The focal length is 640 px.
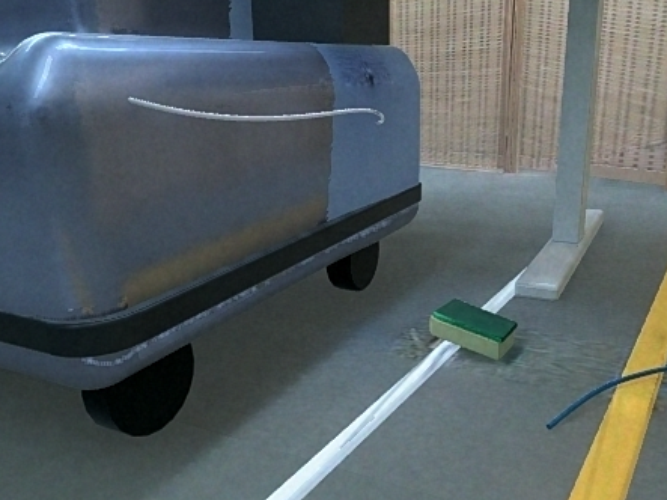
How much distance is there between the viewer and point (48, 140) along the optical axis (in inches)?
19.31

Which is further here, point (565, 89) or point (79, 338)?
point (565, 89)

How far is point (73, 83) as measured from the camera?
49.4 centimetres

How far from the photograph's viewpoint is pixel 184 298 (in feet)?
1.94

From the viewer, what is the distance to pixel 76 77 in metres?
0.50

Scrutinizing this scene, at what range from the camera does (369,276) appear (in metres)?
1.09

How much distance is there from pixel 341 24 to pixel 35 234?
1.565ft

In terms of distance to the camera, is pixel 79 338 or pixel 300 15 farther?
pixel 300 15

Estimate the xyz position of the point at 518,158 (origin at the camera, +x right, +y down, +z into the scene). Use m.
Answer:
(0.628, -0.308, 2.155)

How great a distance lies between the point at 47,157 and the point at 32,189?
28 mm

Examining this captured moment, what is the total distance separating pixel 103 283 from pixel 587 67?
0.94 meters

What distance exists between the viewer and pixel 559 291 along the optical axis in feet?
3.29

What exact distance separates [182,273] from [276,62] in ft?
0.89

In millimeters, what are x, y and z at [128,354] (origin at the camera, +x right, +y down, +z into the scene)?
(-173, 89, 558)

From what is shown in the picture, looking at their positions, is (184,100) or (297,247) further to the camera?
(297,247)

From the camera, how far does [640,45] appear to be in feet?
5.95

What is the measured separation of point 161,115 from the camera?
1.839ft
